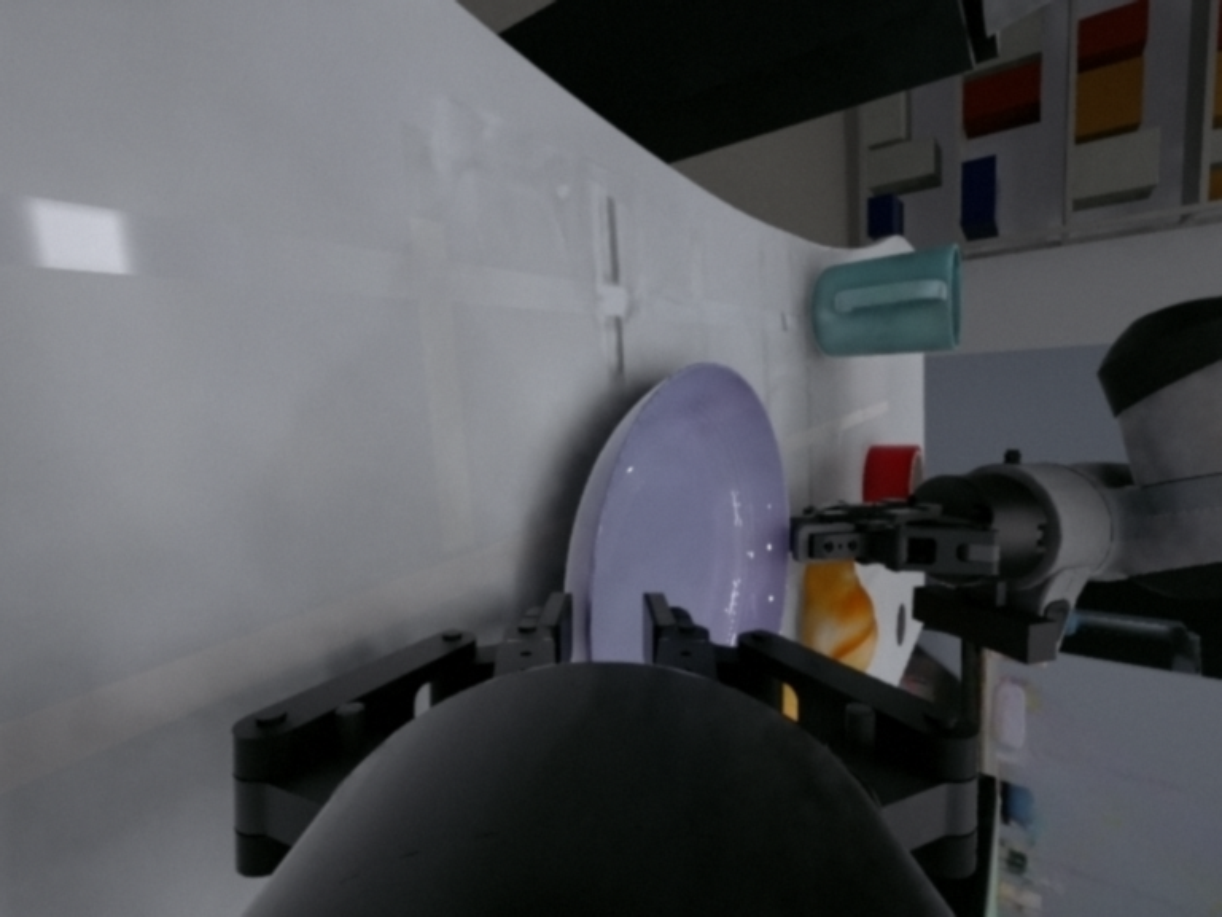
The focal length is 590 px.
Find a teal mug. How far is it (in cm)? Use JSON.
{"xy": [904, 311], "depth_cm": 42.5}
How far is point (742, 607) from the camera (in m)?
0.351
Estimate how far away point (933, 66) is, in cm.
52.5
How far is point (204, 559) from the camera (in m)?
0.132
